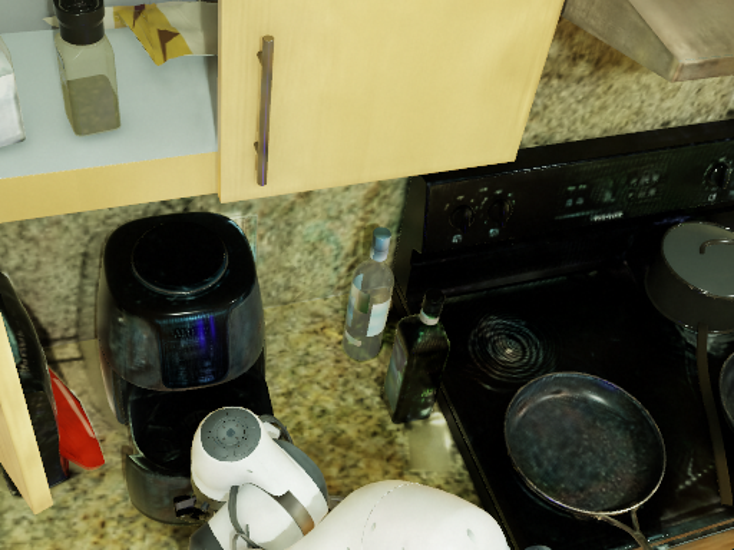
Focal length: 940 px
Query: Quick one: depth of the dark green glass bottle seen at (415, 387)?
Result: Around 1.60 meters.
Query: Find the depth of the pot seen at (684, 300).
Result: Around 1.80 meters.
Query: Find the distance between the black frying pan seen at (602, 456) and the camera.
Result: Around 1.61 meters.
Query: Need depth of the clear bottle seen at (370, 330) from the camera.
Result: Around 1.69 meters.
